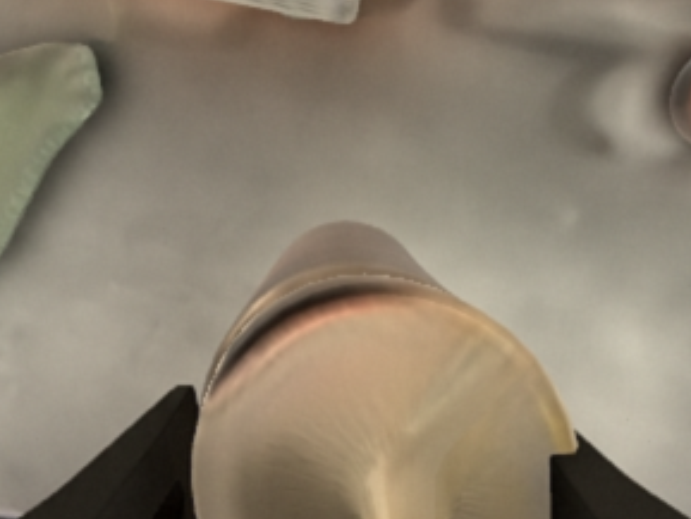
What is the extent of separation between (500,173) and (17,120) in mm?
233

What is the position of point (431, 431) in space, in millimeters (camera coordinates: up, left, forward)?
(-20, -10, 76)

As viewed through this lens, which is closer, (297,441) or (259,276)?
(297,441)

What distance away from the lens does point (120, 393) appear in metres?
0.354

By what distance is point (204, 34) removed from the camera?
332 millimetres

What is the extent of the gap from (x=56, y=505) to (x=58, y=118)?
0.906 feet

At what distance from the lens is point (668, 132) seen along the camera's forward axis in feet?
1.093

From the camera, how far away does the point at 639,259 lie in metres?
0.341

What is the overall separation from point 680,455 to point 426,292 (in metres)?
0.338

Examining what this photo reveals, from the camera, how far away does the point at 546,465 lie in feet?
0.260

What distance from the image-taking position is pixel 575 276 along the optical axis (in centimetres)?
34.2

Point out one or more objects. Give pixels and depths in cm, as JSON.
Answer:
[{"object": "squeeze bottle", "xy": [326, 458], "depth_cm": 7.7}]

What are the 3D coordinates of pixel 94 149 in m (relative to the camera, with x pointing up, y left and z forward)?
(0.056, 0.128, 0.339)

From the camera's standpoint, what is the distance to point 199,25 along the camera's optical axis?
0.331 meters

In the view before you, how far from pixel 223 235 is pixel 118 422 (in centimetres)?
11.7

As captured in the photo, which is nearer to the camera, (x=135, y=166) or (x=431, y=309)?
(x=431, y=309)

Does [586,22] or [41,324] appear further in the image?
[41,324]

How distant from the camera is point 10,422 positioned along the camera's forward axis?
35.7 cm
